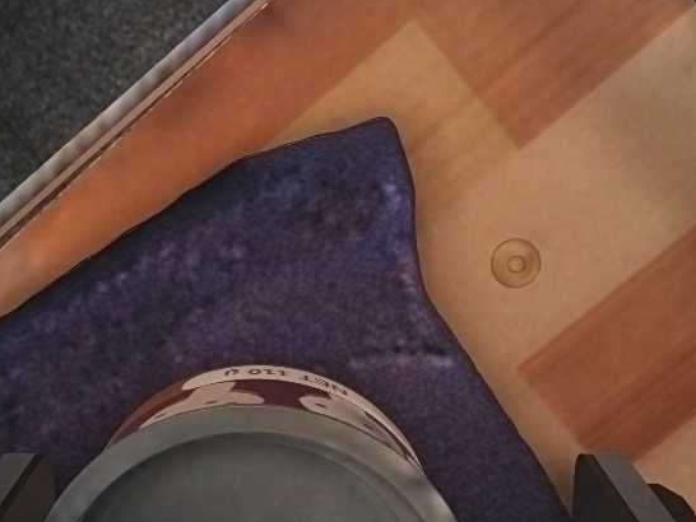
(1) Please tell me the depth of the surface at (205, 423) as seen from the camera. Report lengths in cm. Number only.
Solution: 14.4
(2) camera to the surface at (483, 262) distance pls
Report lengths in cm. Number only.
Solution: 18.4
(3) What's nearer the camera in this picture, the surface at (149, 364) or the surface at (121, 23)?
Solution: surface at (149, 364)
